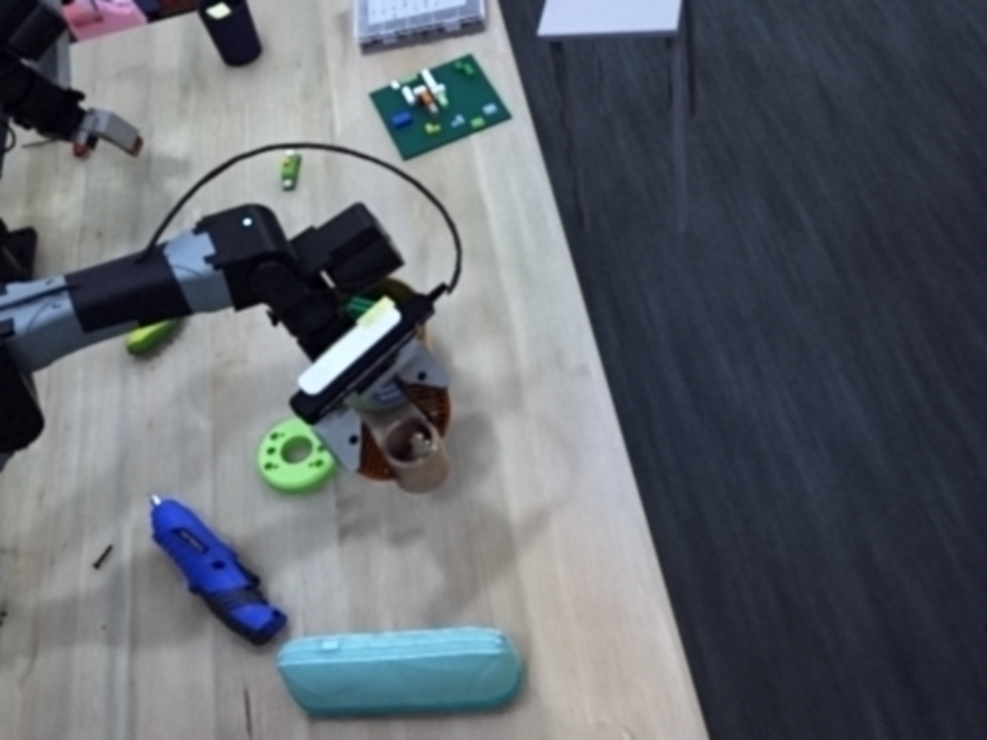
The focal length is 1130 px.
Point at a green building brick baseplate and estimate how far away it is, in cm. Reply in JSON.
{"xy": [451, 99], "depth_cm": 156.5}
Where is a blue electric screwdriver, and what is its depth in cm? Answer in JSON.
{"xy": [195, 552], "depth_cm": 115.1}
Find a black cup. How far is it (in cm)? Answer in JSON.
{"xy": [238, 26], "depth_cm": 164.3}
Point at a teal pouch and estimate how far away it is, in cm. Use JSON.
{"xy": [455, 655], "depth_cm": 99.5}
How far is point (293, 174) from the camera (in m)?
1.514
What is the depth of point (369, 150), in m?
1.537
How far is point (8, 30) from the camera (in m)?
1.270
